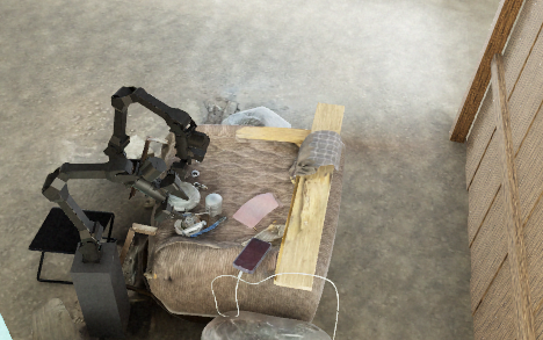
In this image, the depth of the spot at pixel column 159, row 229 is roughly 247cm.
Measured point to point, the spot at pixel column 535, row 29 and the spot at pixel column 482, row 189 are 76cm apart.
The phone at pixel column 245, row 259 lies at roughly 230cm from the camera.
